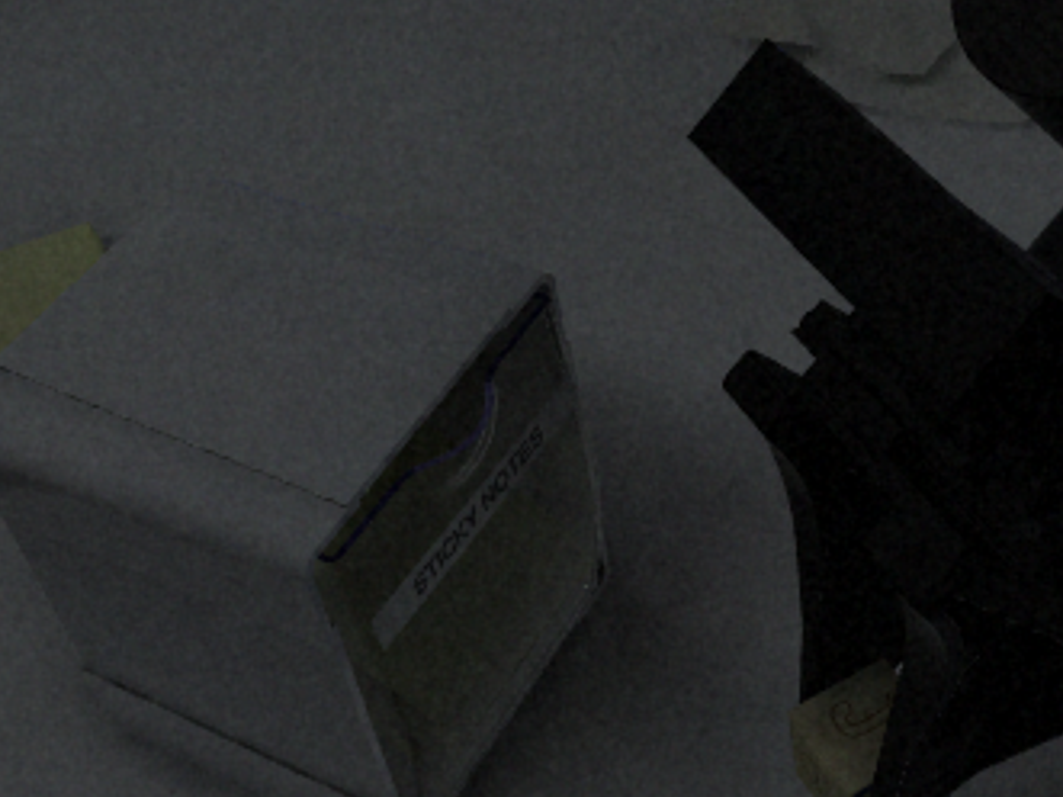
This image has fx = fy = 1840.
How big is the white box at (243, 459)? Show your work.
Physical span ≈ 18.7 cm
Opposite edges: (3, 349), (584, 616)
Span in the image = sqrt((584 - 3)^2 + (616 - 349)^2) = 639 px
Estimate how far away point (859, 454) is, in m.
0.38
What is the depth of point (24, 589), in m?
0.62
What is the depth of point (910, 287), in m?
0.32
